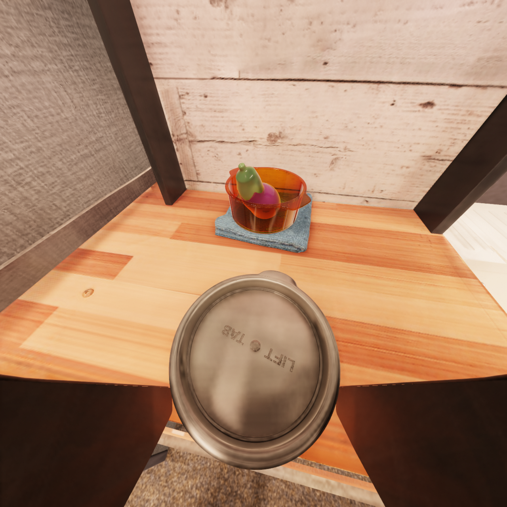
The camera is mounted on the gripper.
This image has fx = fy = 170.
How big a vertical shift, in the gripper frame, aims the gripper at the purple toy eggplant at (262, 193)? Answer in centimeters. Answer: 11.4 up
Please say distance from gripper finger tip until the blue cloth at (292, 237). Answer in centimeters. Just the number. Answer: 13.5
the spot at pixel (240, 181) less than 20 cm from the end effector fingertips
Reply YES or NO. Answer: YES
Lateral offset direction of the spot at pixel (274, 252) relative to the TCP: left or right? Answer: right
pointing at the spot at pixel (385, 65): required horizontal and vertical move
Answer in centimeters. Answer: 11.0 to the right, then 21.8 up
How big is the sideways gap from the hand to the purple toy eggplant at (262, 193), and which way? Answer in centimeters. Answer: 0.7 to the right
What forward distance along the gripper's axis separates the fingertips from the purple toy eggplant at (262, 193)? Answer in centimeters. Just the number. Answer: 8.8
